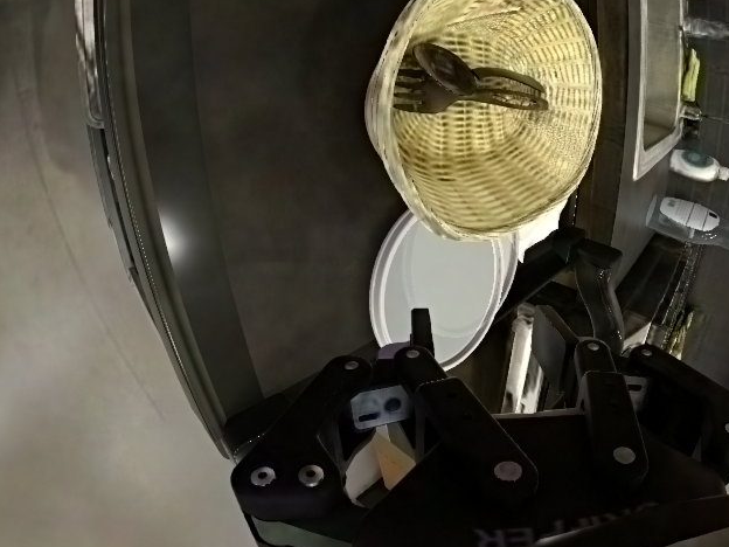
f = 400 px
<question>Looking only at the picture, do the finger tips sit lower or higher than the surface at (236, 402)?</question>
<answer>higher</answer>
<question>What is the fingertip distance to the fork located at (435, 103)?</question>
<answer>roughly 13.2 cm</answer>
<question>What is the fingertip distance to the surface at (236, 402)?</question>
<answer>roughly 13.5 cm</answer>
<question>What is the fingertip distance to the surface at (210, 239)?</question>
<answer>roughly 12.4 cm</answer>
